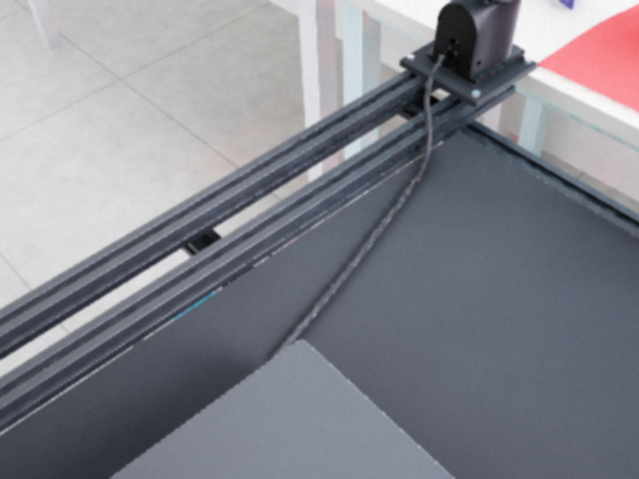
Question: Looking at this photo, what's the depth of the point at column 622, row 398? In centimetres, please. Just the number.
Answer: 66.4

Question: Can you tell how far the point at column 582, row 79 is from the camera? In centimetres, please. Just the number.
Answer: 95.2

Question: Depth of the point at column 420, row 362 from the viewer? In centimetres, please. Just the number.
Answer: 69.5

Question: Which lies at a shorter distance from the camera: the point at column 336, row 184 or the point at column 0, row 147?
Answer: point at column 336, row 184

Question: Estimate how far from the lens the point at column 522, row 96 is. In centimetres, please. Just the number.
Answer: 195.8

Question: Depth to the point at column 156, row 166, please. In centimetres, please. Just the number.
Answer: 201.5

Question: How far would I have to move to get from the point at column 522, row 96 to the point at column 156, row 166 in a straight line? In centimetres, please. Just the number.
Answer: 95.7

